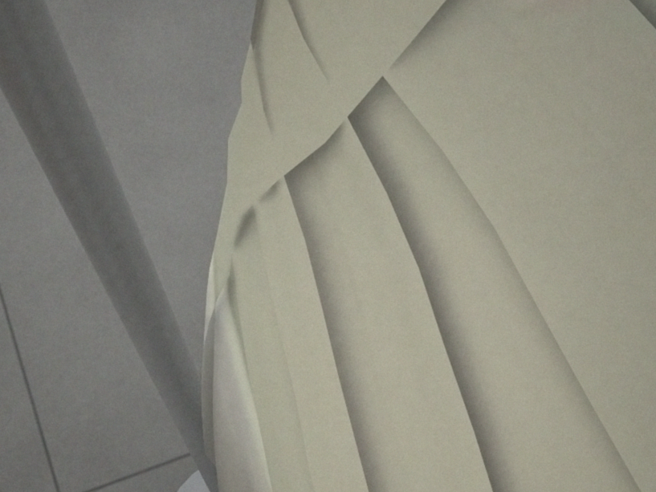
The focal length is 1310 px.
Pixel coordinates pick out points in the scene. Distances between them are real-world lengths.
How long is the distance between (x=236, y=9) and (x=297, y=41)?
103.1cm

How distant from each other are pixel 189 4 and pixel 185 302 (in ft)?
0.973

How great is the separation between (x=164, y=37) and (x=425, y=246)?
41.24 inches

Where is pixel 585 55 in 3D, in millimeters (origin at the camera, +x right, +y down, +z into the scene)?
(26, -19, 134)

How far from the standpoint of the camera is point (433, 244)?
0.574ft

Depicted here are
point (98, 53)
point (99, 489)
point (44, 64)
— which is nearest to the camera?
point (44, 64)

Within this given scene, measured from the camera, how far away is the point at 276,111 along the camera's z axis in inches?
8.23

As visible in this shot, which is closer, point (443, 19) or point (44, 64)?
point (443, 19)

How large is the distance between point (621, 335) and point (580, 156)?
0.78 inches

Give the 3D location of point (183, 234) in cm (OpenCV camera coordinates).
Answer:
(-12.3, -1.0, 111.0)

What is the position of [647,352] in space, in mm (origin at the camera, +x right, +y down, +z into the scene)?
(33, 11, 134)

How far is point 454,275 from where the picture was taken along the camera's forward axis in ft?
0.561

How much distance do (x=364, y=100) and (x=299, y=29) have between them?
1.7 cm

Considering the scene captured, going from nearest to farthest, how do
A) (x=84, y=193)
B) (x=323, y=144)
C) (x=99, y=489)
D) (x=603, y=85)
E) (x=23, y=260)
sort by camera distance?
1. (x=603, y=85)
2. (x=323, y=144)
3. (x=84, y=193)
4. (x=99, y=489)
5. (x=23, y=260)

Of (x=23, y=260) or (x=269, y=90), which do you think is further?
(x=23, y=260)

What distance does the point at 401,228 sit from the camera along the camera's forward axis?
182 millimetres

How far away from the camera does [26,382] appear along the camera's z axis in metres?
1.061

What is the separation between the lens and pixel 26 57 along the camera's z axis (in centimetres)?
35.9

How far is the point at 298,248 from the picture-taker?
206mm

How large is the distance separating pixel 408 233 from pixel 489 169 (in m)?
0.028

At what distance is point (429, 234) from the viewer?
17.5cm

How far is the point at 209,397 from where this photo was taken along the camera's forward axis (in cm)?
39.4

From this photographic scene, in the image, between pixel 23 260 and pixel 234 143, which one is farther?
pixel 23 260
